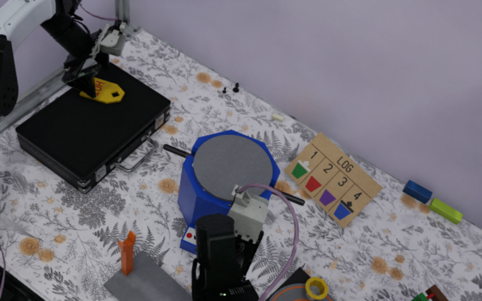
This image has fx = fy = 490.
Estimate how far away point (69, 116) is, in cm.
110.4
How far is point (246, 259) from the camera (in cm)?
81.4
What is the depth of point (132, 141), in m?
1.113
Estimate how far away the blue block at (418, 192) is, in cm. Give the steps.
Physical size: about 6.6 cm
Endpoints: (404, 185), (429, 198)
Size in pixels = sqrt((429 - 404)^2 + (198 - 185)^2) = 28 px
Distance = focal length * physical size / size in pixels = 490 * 6.6 / 28 = 115.5 cm
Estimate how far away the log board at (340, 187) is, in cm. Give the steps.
Physical size: about 19.4 cm
Endpoints: (301, 151), (363, 208)
Size in pixels = sqrt((363 - 301)^2 + (208 - 151)^2) = 84 px
Distance = focal length * physical size / size in pixels = 490 * 19.4 / 84 = 113.2 cm
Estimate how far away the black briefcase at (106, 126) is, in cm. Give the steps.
Physical size: about 30.3 cm
Endpoints: (48, 168), (156, 91)
Size in pixels = sqrt((156 - 48)^2 + (168 - 91)^2) = 133 px
Distance = focal length * physical size / size in pixels = 490 * 30.3 / 133 = 111.6 cm
